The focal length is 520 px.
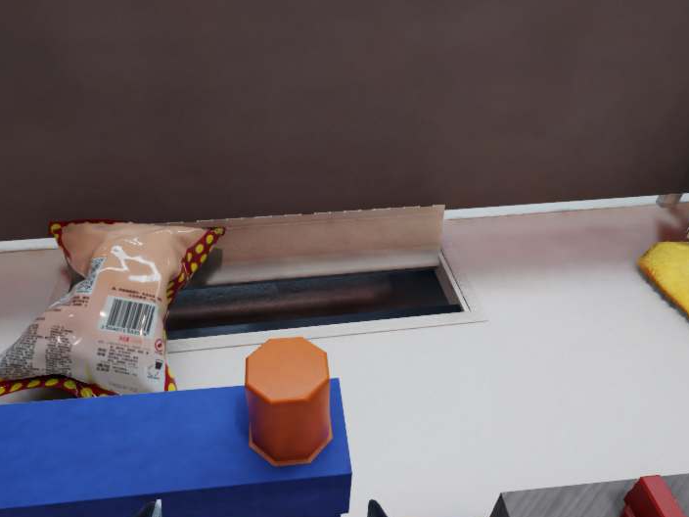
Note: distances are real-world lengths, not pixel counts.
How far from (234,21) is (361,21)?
10.5cm

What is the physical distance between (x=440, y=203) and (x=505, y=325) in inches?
6.30

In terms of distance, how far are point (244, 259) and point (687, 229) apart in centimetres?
50.7

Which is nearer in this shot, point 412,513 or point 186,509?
point 186,509

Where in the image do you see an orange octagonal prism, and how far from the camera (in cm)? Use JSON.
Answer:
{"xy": [291, 420], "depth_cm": 12.3}

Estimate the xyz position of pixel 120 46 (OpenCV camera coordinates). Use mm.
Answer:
(-179, -170, 418)

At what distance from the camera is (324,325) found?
47.4 cm

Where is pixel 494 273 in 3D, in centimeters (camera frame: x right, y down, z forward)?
(15.4, 1.5, 53.9)

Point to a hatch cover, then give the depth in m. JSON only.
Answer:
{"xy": [348, 250], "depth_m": 0.543}

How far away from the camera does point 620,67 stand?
50.5 cm

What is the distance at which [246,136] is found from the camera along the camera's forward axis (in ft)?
1.599

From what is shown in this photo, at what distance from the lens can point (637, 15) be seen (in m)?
0.473

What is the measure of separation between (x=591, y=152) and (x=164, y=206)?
45.3cm

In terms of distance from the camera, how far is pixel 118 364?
1.196ft

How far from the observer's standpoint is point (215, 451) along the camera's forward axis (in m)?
0.137

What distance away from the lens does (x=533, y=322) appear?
1.602 ft

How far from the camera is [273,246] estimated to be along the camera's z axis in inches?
20.70

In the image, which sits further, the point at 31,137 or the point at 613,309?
the point at 613,309

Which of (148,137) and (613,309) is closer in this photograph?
(148,137)
